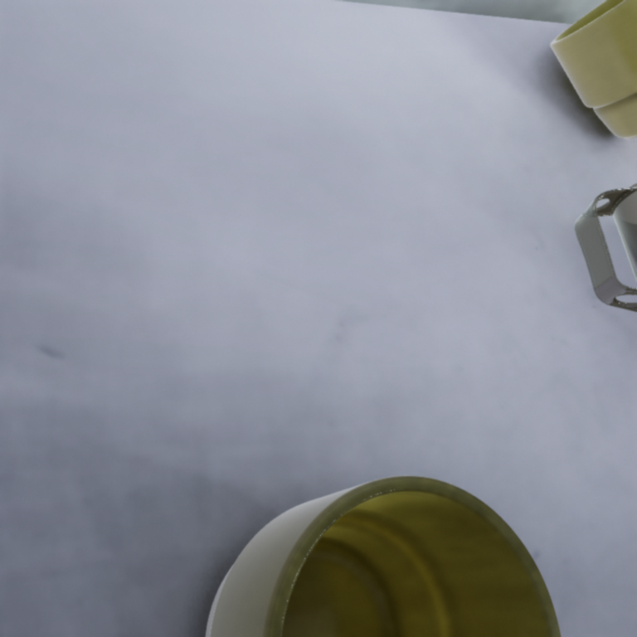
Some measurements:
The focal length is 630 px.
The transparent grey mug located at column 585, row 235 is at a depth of 34.7 centimeters.
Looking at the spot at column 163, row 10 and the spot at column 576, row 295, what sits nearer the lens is the spot at column 163, row 10.
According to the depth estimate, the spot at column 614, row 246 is 36.9 centimeters from the camera.
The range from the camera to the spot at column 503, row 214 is 33.8 centimeters.
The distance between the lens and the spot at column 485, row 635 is 18.9 centimeters.
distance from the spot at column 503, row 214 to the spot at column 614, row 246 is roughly 8.1 centimeters
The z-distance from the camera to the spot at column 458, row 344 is 29.1 centimeters.
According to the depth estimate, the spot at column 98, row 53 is 26.6 centimeters from the camera.
